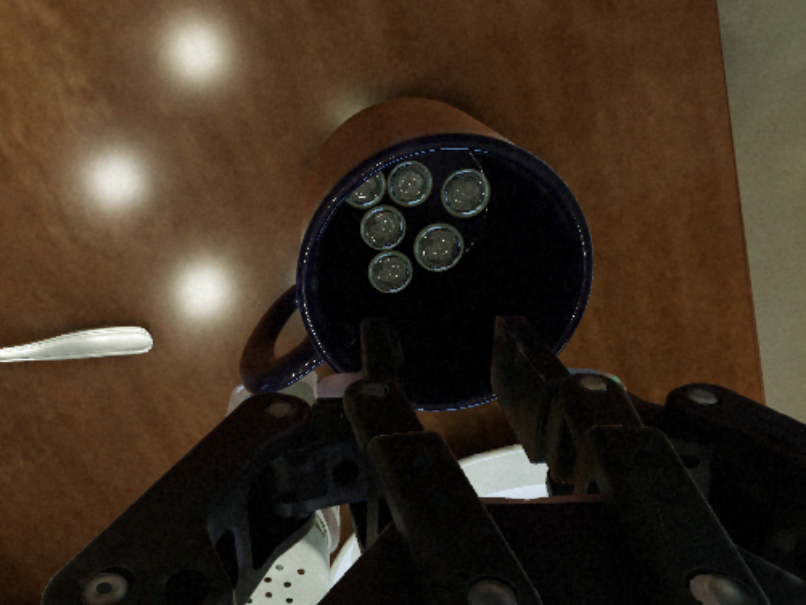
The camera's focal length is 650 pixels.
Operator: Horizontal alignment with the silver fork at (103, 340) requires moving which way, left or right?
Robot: Left.
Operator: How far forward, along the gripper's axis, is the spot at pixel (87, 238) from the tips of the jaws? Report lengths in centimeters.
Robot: 11.0 cm.
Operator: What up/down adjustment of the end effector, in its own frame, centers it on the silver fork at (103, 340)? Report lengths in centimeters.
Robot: Down 4.4 cm.
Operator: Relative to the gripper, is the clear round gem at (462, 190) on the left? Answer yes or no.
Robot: No.
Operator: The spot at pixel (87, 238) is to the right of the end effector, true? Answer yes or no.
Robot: No.
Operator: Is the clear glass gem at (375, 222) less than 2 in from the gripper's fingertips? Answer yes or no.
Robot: No.
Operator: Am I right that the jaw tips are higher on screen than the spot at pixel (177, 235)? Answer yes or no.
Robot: No.
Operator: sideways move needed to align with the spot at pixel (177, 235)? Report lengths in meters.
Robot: Left 0.091 m.
